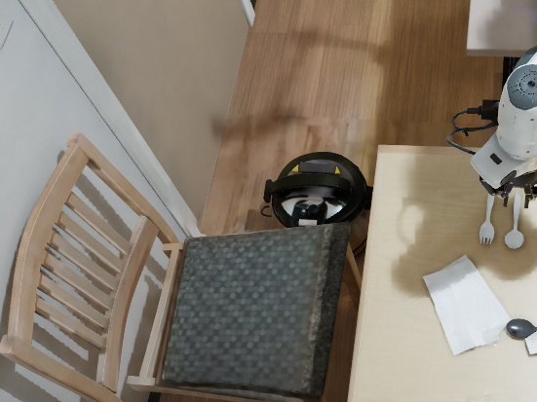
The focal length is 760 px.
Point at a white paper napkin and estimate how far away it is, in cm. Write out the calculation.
Location: (470, 293)
Edges: (444, 266), (486, 343)
Size in the image = sqrt((486 - 444)**2 + (343 - 266)**2) = 88 px
Actual size ~ 16.8 cm
Distance from the camera = focal length * actual size / size in the image = 760 * 16.8 / 88 = 145.1 cm
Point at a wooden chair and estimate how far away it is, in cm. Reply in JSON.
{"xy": [157, 346], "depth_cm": 182.7}
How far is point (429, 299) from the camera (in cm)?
143.3
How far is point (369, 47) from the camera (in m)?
2.734
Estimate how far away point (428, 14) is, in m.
2.774
